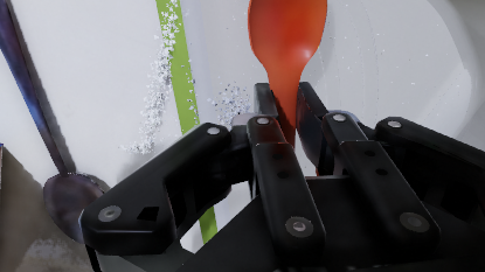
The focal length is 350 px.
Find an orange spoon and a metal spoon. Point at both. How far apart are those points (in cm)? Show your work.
Orange spoon: pixel (295, 14), depth ≈ 15.2 cm
Metal spoon: pixel (66, 187), depth ≈ 21.3 cm
Gap across the image ≈ 15.3 cm
Depth gap = 21.3 - 15.2 = 6.1 cm
Total distance = sqrt(gap across the image^2 + depth gap^2) = sqrt(15.3^2 + 6.1^2) = 16.5 cm
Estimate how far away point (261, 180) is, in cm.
9.5
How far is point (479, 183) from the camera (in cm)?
10.3
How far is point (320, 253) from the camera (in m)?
0.076
